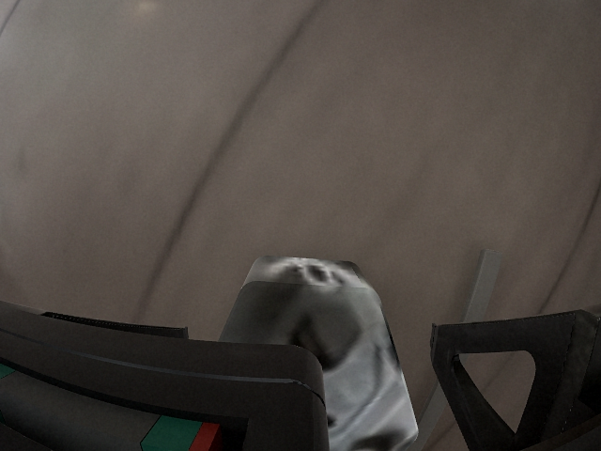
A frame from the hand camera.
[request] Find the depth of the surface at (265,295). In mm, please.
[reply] I'd say 90 millimetres.
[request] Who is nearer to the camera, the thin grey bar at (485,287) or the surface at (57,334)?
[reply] The surface at (57,334), by the look of it.
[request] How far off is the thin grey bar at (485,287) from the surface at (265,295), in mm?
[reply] They're about 90 millimetres apart.
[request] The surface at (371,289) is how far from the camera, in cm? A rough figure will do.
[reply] Estimated at 9 centimetres.
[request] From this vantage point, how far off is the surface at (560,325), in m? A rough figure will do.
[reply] Around 0.04 metres.
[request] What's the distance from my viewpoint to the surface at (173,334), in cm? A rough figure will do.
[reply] Approximately 9 centimetres.
